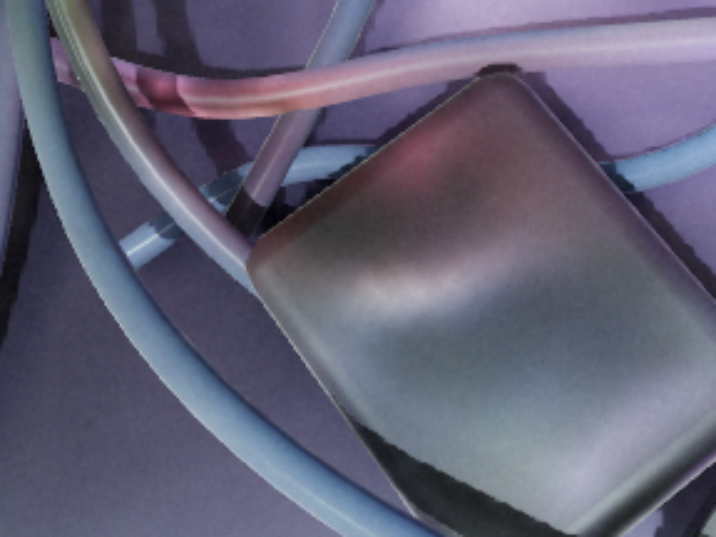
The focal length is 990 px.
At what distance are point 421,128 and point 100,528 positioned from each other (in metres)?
0.087

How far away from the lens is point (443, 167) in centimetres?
14.1

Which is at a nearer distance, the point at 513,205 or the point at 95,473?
the point at 513,205

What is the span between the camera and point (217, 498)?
0.173 m

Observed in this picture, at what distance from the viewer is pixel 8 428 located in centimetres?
18.3

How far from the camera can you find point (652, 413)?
130 millimetres

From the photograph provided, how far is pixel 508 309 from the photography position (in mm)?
136

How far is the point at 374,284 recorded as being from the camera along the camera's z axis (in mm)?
140

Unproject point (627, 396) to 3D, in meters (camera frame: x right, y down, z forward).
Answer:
(0.036, 0.017, 0.131)

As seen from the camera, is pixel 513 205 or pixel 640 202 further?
pixel 640 202

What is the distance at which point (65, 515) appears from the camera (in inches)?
7.02

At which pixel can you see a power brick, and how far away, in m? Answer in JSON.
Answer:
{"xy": [451, 297], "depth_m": 0.138}

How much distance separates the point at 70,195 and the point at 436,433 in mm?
64

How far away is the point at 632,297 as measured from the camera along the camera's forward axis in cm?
13.2

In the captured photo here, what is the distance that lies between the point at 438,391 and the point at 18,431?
0.083 meters

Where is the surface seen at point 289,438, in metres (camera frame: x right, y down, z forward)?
(-0.008, 0.021, 0.129)
